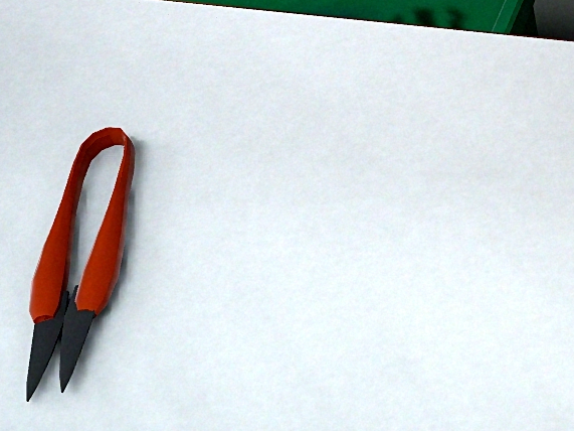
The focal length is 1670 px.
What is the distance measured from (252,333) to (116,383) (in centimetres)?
4.0

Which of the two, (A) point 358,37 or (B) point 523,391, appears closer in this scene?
(B) point 523,391

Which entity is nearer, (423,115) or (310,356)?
(310,356)

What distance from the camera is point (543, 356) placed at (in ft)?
1.37

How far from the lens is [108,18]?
58.8cm

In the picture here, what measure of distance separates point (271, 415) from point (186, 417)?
2.4 cm

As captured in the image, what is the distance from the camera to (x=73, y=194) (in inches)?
20.10

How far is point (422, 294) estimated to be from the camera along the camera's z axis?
1.460 feet

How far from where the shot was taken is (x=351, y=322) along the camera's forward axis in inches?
17.53

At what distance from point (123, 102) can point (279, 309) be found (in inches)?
4.84

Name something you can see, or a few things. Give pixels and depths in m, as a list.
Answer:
- small red scissors (55, 286): 0.481 m

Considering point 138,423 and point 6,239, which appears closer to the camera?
point 138,423

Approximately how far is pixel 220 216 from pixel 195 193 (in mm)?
15

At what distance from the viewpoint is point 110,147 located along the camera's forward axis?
53.3 centimetres

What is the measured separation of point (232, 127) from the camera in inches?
20.54

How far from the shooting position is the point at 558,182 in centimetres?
46.0

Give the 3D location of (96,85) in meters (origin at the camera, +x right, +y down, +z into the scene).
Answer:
(-0.064, -0.044, 0.561)

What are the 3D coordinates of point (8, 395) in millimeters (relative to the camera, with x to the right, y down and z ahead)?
(-77, 50, 464)
